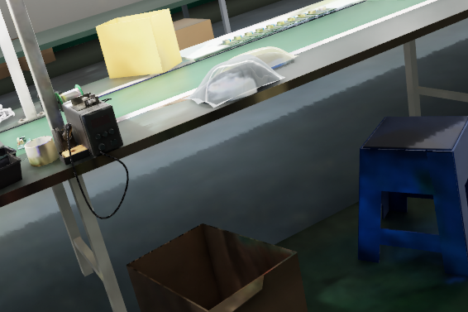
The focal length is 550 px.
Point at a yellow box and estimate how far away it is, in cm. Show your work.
Location: (122, 39)
Edges: (103, 54), (176, 36)
Size in the image = √((176 − 103)² + (54 − 36)²) = 75 px
Real size ≈ 31.7 cm
Distance from the camera = focal length × real size ÷ size in the image = 550 × 31.7 ÷ 75 = 232.5 cm
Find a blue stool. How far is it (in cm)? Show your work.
Location: (384, 175)
Edges: (419, 116), (419, 249)
Size in the image = 249 − 116 = 133 px
Real size ≈ 44.8 cm
Distance from the camera = focal length × real size ÷ size in the image = 550 × 44.8 ÷ 133 = 185.3 cm
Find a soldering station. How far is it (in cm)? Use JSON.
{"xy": [88, 123], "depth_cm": 147.0}
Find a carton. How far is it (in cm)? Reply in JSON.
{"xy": [240, 301], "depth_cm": 137.1}
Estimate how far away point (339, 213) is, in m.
2.271
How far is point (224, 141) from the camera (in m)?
3.322
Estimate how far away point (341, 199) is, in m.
2.377
